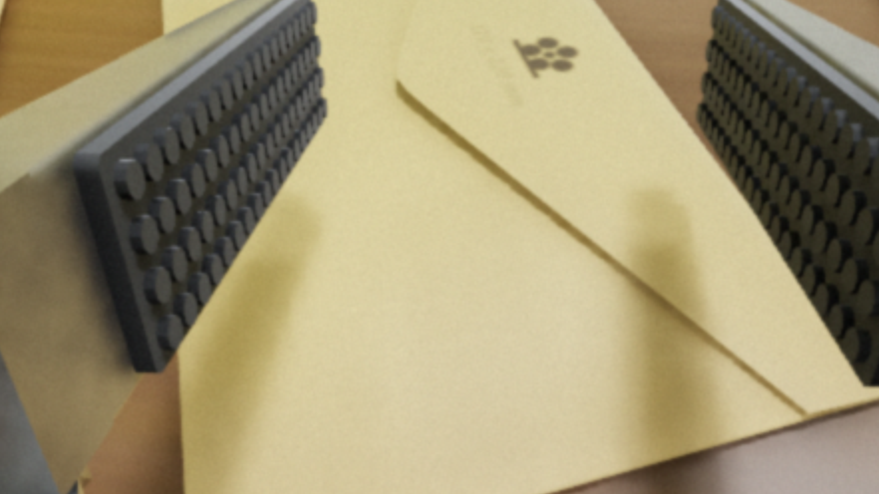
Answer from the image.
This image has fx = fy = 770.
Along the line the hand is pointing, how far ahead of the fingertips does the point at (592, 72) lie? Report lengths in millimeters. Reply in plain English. Along where the gripper points, the separation between its tips and the point at (592, 72) is 49 millimeters.
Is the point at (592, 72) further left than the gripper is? no
